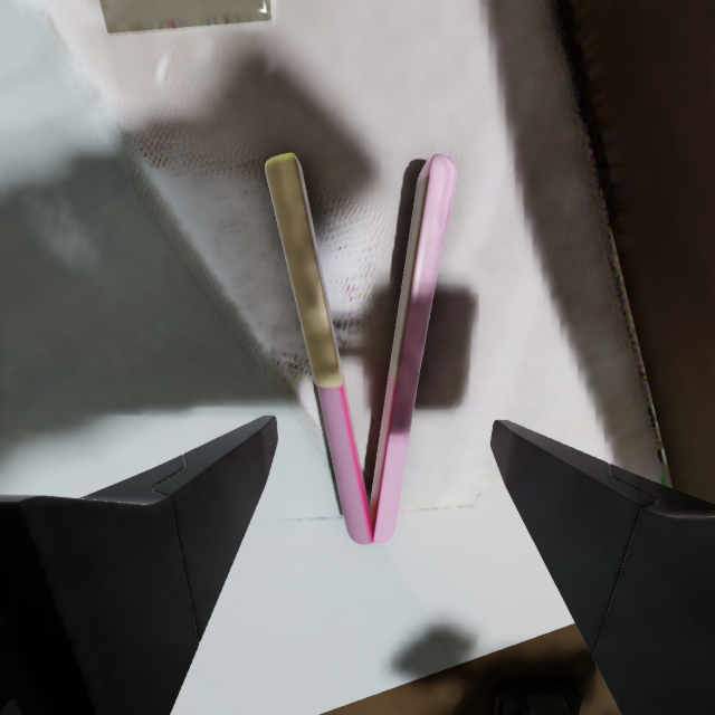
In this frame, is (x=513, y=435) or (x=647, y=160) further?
(x=647, y=160)

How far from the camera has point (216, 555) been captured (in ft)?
0.236

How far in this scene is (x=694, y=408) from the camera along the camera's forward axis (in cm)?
14.8

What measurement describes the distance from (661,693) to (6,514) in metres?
0.097

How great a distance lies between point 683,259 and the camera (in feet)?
0.391

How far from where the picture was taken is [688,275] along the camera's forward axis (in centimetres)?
12.0

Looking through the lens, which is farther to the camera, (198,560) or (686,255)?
(686,255)

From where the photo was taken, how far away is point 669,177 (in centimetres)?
11.0

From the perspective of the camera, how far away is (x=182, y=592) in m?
0.061

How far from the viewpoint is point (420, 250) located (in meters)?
0.125

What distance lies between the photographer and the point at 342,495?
164mm

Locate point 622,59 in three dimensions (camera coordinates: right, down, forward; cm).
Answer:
(9.0, -10.1, 10.8)

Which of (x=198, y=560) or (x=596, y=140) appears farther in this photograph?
(x=596, y=140)

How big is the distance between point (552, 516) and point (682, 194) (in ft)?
0.388

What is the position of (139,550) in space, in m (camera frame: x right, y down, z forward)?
(-0.034, 0.030, 0.050)

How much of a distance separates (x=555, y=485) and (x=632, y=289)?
0.128 metres

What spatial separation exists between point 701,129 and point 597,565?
0.127 meters
